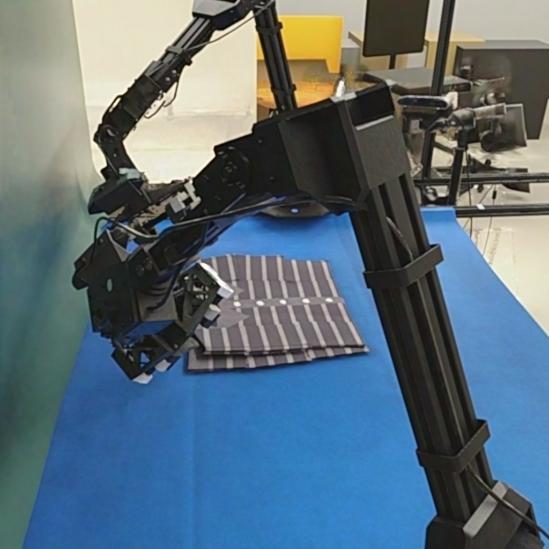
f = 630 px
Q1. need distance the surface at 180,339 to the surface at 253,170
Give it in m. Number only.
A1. 0.393

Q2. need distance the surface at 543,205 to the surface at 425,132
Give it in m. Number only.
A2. 0.287

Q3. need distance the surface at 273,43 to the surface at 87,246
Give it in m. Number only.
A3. 0.467

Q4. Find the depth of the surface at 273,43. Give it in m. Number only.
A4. 1.064

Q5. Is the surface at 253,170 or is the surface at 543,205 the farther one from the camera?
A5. surface at 543,205

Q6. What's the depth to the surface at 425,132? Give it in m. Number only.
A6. 1.367

